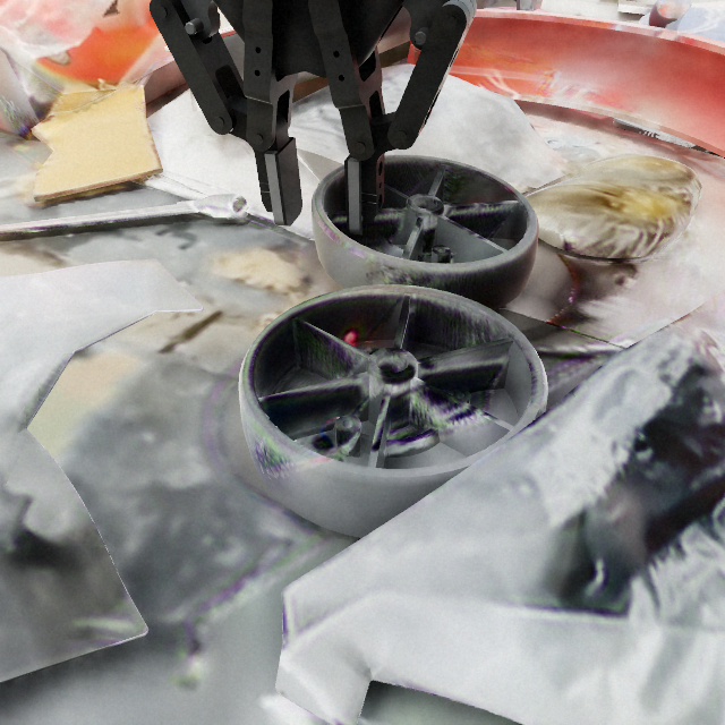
the spot at pixel (221,131) further from lens than the silver wrench located at (227,202)
Answer:
no
the spot at pixel (614,82) further from lens than the spot at pixel (461,179)
Answer:
yes
the spot at pixel (402,673) further from lens than the spot at pixel (101,221)
Answer:
no
the spot at pixel (358,272) further from lens than the spot at pixel (299,636)
Answer:
yes
Distance from the spot at pixel (221,131) to the silver wrench located at (227,202)? Answer in cm. Reply in plain English.
Answer:
I get 8.2 centimetres.
